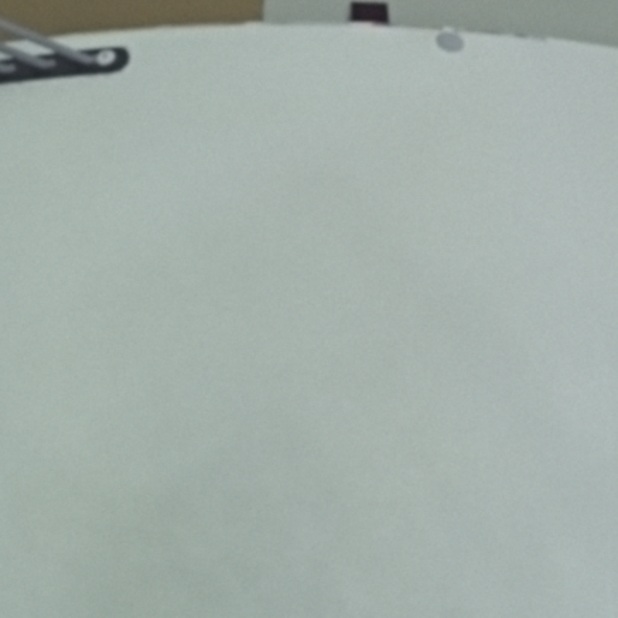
**How far off is the spot at (140, 238) from the spot at (366, 556)? Answer in cm.**
approx. 16.9 cm

**How far off is the spot at (415, 372) from the spot at (547, 156)? Answer in cm.**
approx. 12.9 cm

**How far off is the spot at (318, 400) from the spot at (398, 143)? Answer in cm.**
approx. 12.9 cm

**I'd like the distance from the camera to the spot at (366, 556). Answer in cm.**
approx. 24.9 cm

**Which is farther away in this picture, the spot at (318, 400) or the spot at (547, 156)?**
the spot at (547, 156)

**Could you check which is nearer to the camera, the spot at (398, 143) or the spot at (318, 543)?**
the spot at (318, 543)

**Tell me how far into the scene the spot at (415, 372) sits, measured from the camera. Answer in cm.**
approx. 27.6 cm

**How much distance separates the camera from the spot at (140, 238)? Answer in cm.**
approx. 30.1 cm

